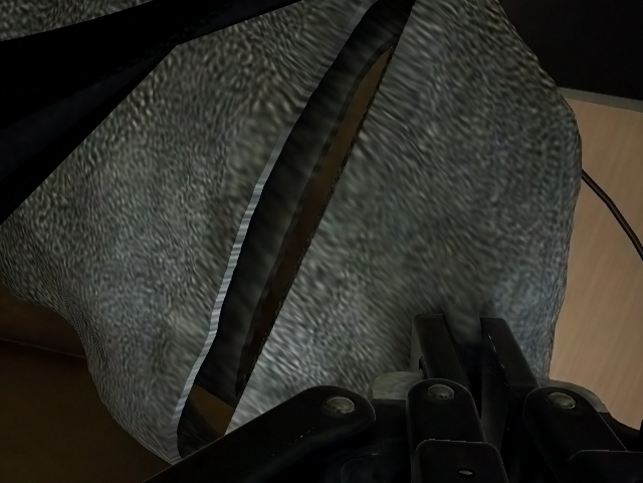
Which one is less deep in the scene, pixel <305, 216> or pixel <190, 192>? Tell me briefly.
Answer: Between pixel <305, 216> and pixel <190, 192>, the lens is nearest to pixel <190, 192>.
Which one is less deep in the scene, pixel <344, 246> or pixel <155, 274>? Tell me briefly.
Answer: Between pixel <344, 246> and pixel <155, 274>, the lens is nearest to pixel <344, 246>.
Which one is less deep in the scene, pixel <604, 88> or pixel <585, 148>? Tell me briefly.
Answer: Between pixel <604, 88> and pixel <585, 148>, the lens is nearest to pixel <604, 88>.
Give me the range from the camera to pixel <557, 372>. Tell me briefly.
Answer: From the viewpoint of this photo, pixel <557, 372> is 969 mm away.
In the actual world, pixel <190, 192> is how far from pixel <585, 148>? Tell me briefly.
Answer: The direct distance between pixel <190, 192> and pixel <585, 148> works out to 783 mm.
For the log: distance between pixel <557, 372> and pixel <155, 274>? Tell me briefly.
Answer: The segment joining pixel <557, 372> and pixel <155, 274> has a length of 861 mm.
